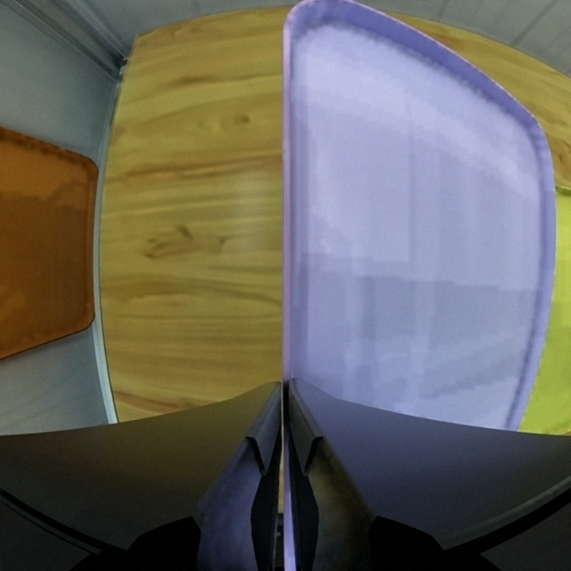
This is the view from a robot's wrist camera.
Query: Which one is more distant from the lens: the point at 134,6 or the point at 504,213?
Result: The point at 134,6.
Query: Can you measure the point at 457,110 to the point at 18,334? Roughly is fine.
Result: About 0.39 m.
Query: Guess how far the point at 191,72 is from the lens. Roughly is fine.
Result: About 0.23 m.
